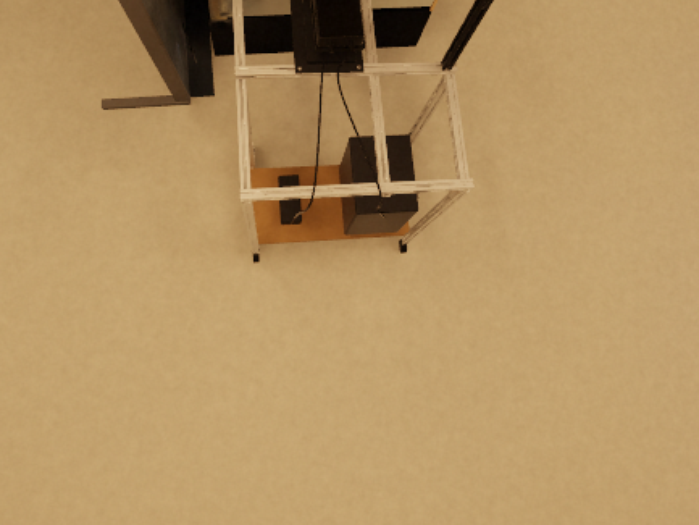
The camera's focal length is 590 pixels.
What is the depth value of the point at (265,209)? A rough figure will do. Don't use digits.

one hundred sixty-nine centimetres

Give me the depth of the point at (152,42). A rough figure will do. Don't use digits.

one hundred forty-two centimetres

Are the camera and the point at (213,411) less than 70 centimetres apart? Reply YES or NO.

NO

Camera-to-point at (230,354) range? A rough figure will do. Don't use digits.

one hundred seventy centimetres

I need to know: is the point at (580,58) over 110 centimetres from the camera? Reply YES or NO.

YES

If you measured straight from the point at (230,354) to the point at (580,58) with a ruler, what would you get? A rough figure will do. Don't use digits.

one hundred fifty-two centimetres

